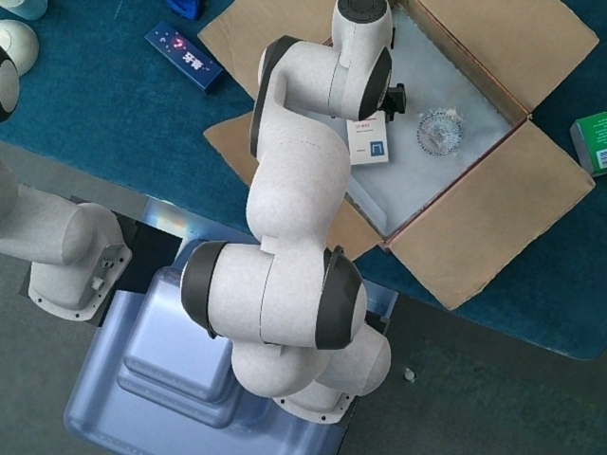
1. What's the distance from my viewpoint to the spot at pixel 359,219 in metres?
~1.65 meters
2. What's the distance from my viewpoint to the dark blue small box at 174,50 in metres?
~1.89 meters
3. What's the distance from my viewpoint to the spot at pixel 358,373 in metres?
~1.42 meters
